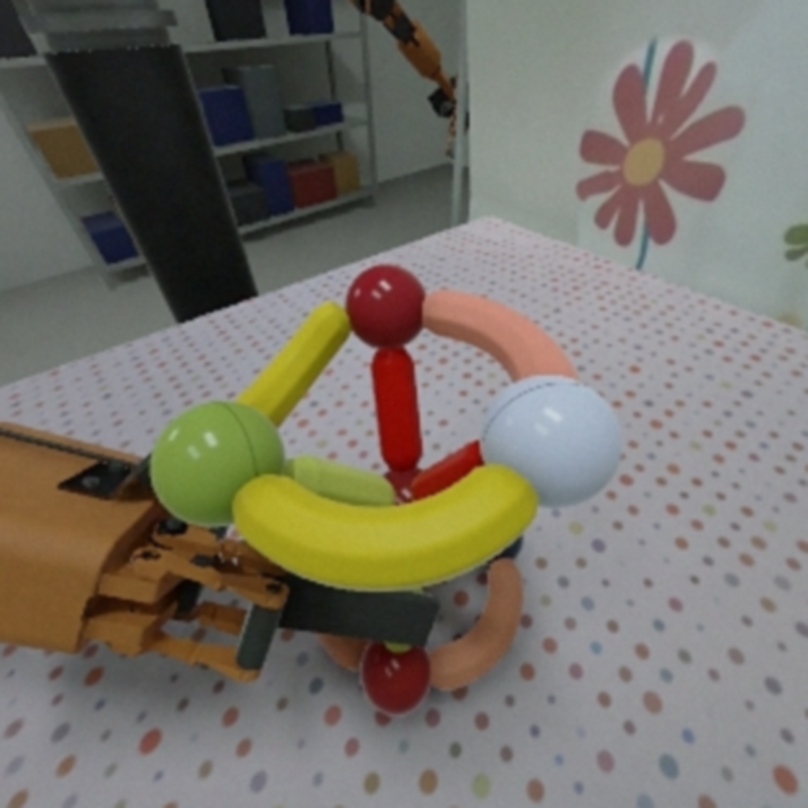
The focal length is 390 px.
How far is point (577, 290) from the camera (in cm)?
47.2
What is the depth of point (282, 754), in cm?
18.3
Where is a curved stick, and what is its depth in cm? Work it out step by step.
Location: (444, 660)
Edge pixels: (442, 690), (521, 574)
Span in pixels = √((521 - 442)² + (690 - 574)²) = 140 px
True span ≈ 6.8 cm
Distance = focal length × true span / span in pixels = 390 × 6.8 / 140 = 18.9 cm
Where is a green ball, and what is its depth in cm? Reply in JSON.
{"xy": [204, 475], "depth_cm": 9.4}
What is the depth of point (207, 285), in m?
0.629
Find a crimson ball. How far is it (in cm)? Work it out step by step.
Location: (381, 686)
Edge pixels: (359, 678), (430, 678)
Span in pixels = 430 - 359 = 71 px
True span ≈ 3.2 cm
Distance = focal length × true span / span in pixels = 390 × 3.2 / 71 = 17.6 cm
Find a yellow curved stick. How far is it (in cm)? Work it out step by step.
Location: (407, 543)
Edge pixels: (242, 537), (531, 523)
Span in pixels = √((531 - 242)² + (537 - 523)²) = 289 px
True span ≈ 6.7 cm
Distance = focal length × true span / span in pixels = 390 × 6.7 / 289 = 9.0 cm
